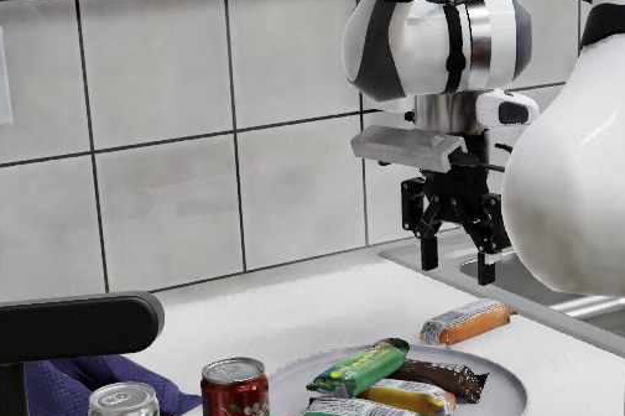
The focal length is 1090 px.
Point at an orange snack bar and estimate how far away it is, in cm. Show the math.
Position in the image: (436, 327)
Edge pixels: (421, 339), (507, 306)
Span in pixels = √((507 - 421)² + (339 - 306)²) = 92 px
True span ≈ 11.1 cm
Depth = focal length × true span / span in pixels = 1090 × 11.1 / 92 = 131.5 cm
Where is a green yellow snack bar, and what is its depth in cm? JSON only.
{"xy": [338, 375], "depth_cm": 102.5}
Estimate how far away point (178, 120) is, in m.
1.436
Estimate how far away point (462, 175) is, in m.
1.152
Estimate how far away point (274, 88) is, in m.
1.489
